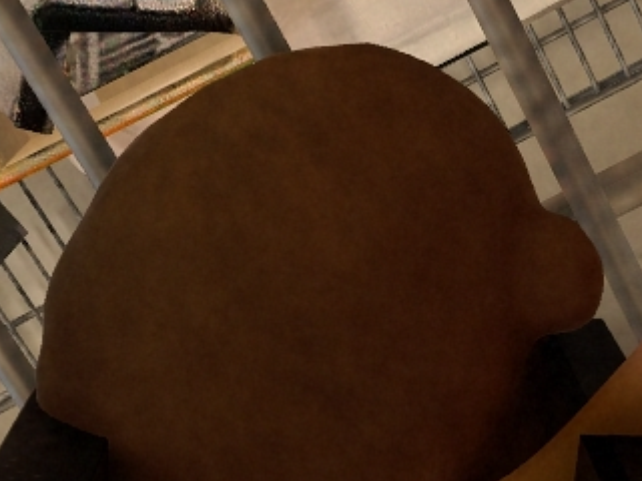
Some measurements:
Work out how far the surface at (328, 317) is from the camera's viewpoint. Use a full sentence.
From the viewpoint of this photo, the surface at (328, 317) is 0.083 meters away.
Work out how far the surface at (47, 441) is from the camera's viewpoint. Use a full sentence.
From the viewpoint of this photo, the surface at (47, 441) is 0.083 meters away.
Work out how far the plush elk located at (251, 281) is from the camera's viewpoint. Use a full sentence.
From the viewpoint of this photo, the plush elk located at (251, 281) is 0.083 meters away.
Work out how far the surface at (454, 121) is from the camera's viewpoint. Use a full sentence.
From the viewpoint of this photo, the surface at (454, 121) is 0.091 meters away.
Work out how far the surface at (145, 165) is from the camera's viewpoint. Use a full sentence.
From the viewpoint of this photo, the surface at (145, 165) is 0.088 meters away.
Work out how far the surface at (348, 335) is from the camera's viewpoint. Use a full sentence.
From the viewpoint of this photo, the surface at (348, 335) is 0.083 meters away.
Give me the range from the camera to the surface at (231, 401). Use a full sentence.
Along the camera's viewing axis, the surface at (231, 401) is 0.082 meters out.
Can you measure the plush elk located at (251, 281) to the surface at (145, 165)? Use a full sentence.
The 3D distance between the plush elk located at (251, 281) and the surface at (145, 165) comes to 0.013 meters.
